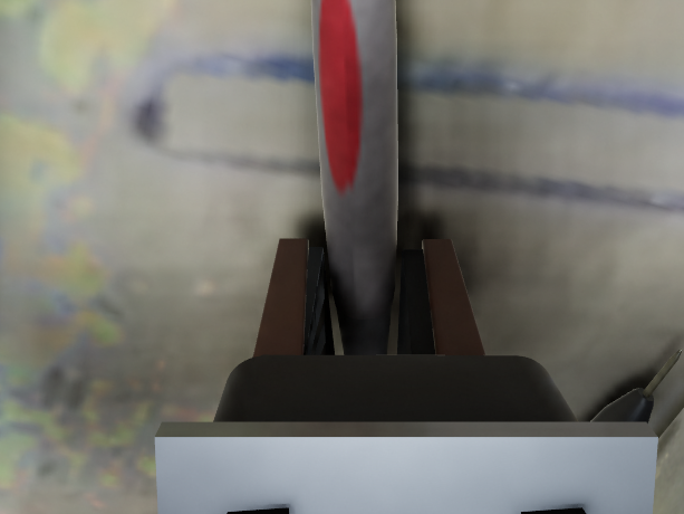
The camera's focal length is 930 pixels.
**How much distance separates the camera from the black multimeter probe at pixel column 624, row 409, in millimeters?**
164 millimetres

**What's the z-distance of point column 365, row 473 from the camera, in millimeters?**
51 millimetres

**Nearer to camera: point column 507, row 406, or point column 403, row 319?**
point column 507, row 406

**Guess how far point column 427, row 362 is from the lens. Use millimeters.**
66 millimetres

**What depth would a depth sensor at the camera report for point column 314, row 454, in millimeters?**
50 millimetres

